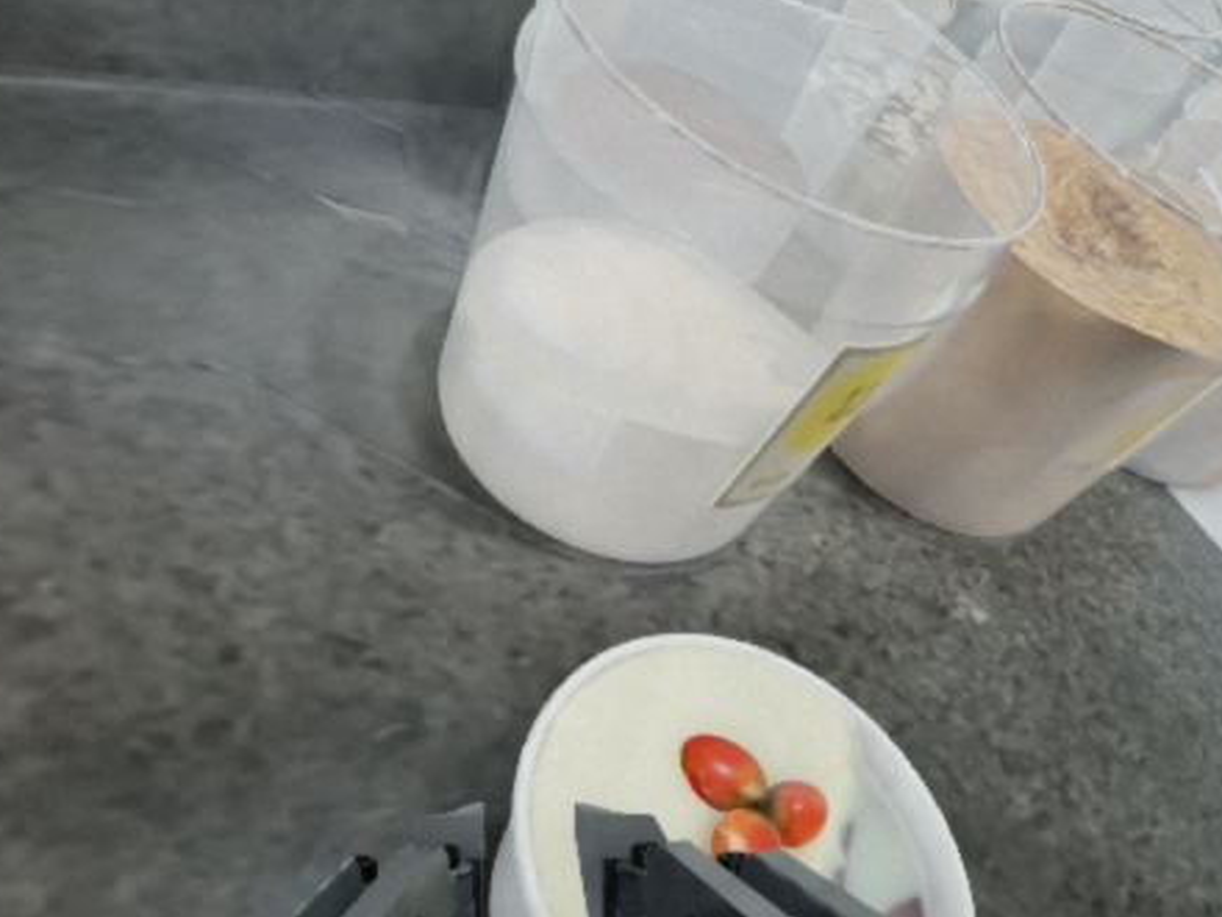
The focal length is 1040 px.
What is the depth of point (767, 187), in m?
0.271
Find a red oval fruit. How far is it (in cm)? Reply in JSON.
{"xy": [704, 765], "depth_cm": 28.6}
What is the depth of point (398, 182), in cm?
51.6
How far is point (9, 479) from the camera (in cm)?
35.1
